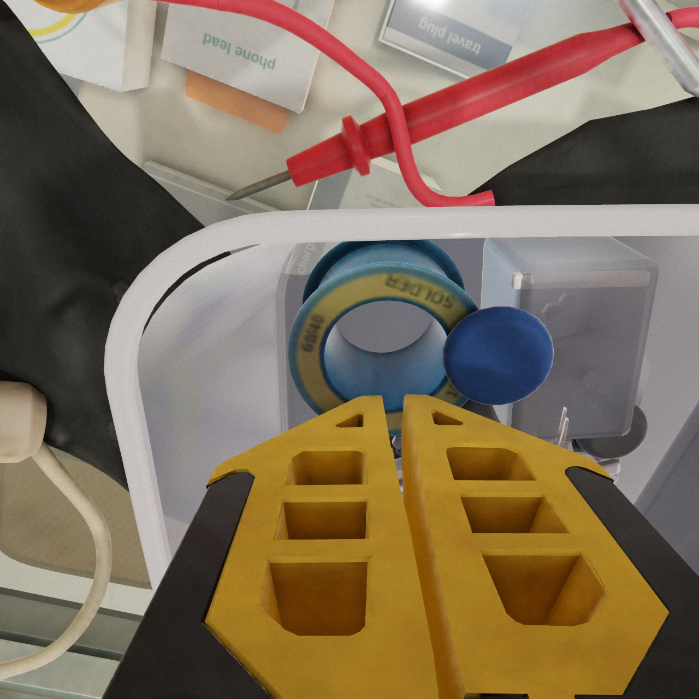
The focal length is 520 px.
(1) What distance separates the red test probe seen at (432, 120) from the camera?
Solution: 0.11 m
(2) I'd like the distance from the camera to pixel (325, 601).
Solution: 0.06 m
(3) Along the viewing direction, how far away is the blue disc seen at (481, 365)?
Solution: 0.10 m
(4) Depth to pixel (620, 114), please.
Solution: 0.11 m
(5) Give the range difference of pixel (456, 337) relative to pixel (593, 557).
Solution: 0.04 m
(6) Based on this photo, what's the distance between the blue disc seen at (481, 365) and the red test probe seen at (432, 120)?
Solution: 0.05 m
